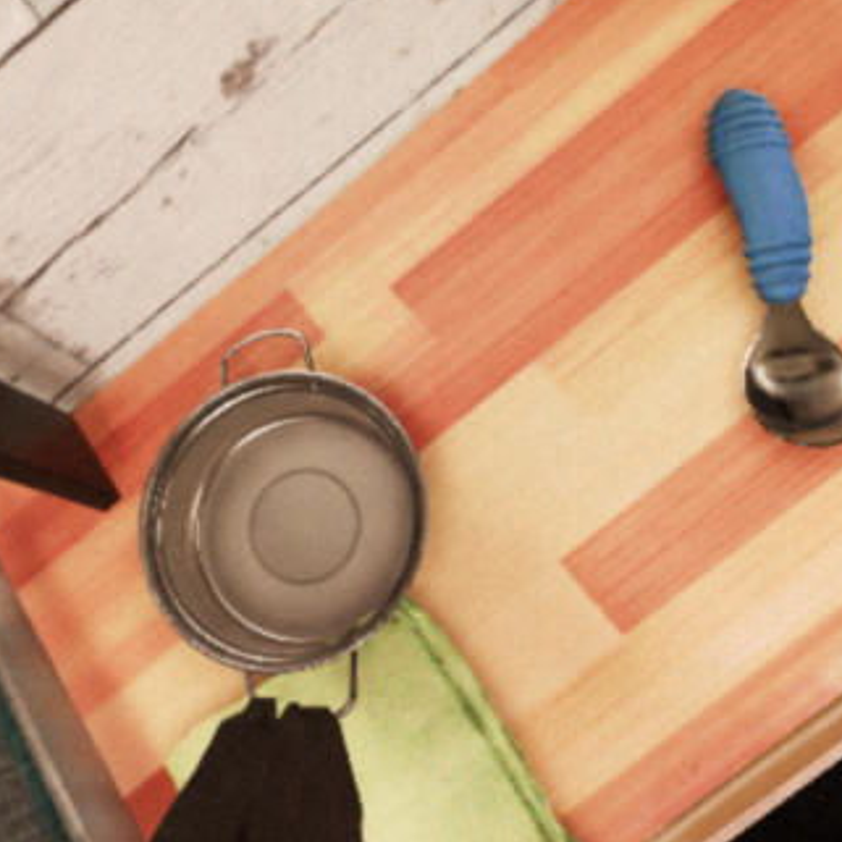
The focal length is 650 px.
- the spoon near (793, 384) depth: 20.8 cm
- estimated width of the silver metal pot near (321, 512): 9.8 cm
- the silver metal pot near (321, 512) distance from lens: 23.7 cm
